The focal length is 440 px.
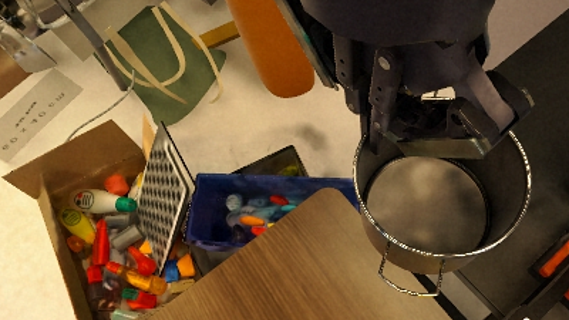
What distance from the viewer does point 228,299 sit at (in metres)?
0.383

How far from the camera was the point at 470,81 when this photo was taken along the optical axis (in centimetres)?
16.2

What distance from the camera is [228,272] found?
394mm

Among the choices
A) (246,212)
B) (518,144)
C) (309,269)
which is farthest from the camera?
(246,212)

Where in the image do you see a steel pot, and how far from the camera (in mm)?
[448,216], 290 mm

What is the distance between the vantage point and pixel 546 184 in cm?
34.4

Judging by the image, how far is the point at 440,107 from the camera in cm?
21.4

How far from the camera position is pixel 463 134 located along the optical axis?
0.563 ft

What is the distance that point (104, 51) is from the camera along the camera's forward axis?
109.8 cm

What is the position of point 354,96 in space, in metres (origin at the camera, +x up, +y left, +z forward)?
(0.033, -0.036, 0.223)

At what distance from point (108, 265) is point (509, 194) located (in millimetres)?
981

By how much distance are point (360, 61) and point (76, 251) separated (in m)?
1.122

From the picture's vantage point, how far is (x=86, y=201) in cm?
112.5

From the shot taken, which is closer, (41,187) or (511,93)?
(511,93)

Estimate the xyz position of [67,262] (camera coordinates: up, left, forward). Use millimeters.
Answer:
(-232, 486, 1017)

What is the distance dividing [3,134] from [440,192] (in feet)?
5.015

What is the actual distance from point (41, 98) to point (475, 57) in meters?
1.594
